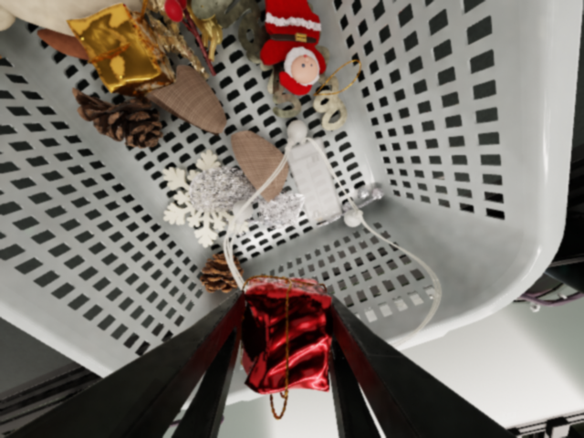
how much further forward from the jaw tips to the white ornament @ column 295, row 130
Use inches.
approx. 3.5 in
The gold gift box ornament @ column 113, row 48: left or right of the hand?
left
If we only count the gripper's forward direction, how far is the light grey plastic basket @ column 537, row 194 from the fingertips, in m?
approx. 0.010 m
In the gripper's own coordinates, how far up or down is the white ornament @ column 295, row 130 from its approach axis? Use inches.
3.2 in up
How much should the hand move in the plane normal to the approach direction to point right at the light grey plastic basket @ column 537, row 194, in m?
0.109 m right, 0.050 m up
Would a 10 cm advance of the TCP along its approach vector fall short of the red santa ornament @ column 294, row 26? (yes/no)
no
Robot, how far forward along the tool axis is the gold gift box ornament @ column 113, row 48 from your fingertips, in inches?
approx. 2.4 in
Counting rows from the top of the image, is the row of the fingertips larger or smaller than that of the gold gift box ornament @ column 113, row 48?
larger
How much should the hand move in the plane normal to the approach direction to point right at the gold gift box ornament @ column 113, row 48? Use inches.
3.9 in left, 4.8 in up
